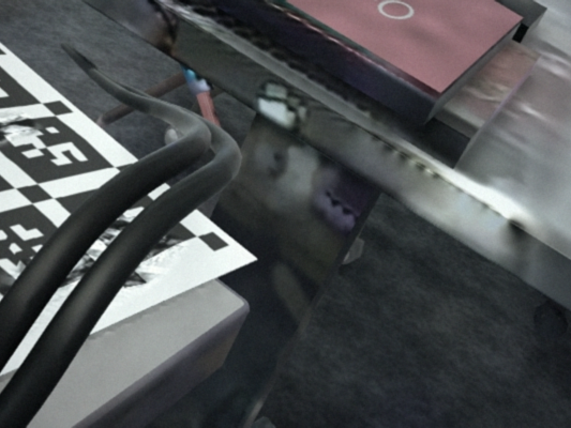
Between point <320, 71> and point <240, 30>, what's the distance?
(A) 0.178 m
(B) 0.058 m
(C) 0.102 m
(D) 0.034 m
B
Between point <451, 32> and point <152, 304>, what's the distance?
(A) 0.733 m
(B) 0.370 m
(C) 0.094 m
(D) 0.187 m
B
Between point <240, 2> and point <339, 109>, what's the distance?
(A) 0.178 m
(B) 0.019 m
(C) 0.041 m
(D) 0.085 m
D
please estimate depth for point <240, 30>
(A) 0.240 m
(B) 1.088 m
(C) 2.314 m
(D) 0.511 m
D
